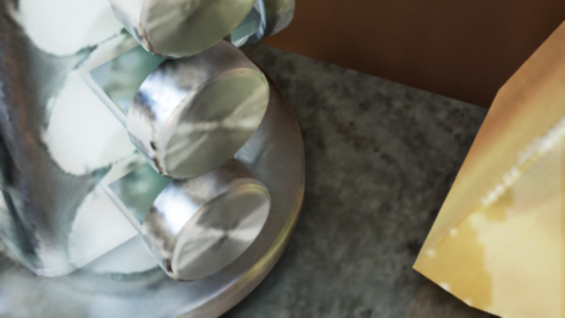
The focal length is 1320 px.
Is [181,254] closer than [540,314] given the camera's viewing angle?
Yes

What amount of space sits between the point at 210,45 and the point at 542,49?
0.194m

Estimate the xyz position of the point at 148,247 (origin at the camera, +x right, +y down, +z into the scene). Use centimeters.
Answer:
(-4.7, 3.1, 46.4)

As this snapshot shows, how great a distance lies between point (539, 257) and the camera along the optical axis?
0.479 metres

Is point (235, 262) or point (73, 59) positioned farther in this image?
point (235, 262)

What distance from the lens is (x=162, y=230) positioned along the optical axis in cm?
45.3

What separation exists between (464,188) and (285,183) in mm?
75

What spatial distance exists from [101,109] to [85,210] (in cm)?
4.8

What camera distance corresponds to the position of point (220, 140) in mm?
432

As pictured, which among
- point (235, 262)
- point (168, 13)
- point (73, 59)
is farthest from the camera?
point (235, 262)

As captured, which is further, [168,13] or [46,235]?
[46,235]

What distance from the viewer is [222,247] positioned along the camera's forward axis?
47.4 centimetres

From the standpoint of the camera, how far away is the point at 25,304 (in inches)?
19.83

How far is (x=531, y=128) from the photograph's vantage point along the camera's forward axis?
469mm

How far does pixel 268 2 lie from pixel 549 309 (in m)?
0.163

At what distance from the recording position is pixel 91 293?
0.506m

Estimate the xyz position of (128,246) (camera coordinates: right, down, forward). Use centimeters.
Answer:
(-6.1, 3.4, 52.0)

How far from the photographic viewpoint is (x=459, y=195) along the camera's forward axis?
51.7cm

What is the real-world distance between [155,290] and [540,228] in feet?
0.485

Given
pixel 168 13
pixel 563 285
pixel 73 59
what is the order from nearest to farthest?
1. pixel 168 13
2. pixel 73 59
3. pixel 563 285

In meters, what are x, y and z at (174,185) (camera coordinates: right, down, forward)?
(-0.037, 0.009, 0.454)

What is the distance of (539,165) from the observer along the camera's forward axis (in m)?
0.445

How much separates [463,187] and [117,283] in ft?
0.458
